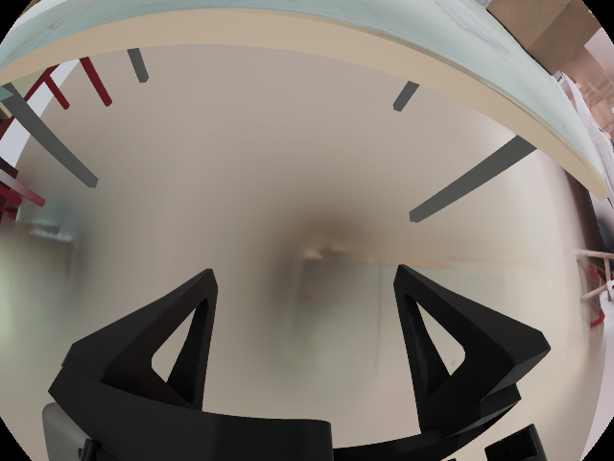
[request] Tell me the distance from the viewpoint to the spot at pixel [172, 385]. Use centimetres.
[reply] Close to 8.0 centimetres.
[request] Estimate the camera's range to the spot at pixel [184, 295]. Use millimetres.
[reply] About 82 millimetres.
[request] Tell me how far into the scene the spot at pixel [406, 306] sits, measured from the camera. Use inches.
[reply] 4.1 inches, roughly.
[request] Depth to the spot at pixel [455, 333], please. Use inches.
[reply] It's roughly 2.5 inches from the lens.
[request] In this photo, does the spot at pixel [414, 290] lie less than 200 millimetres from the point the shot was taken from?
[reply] yes
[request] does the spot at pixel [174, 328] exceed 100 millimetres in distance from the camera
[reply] no
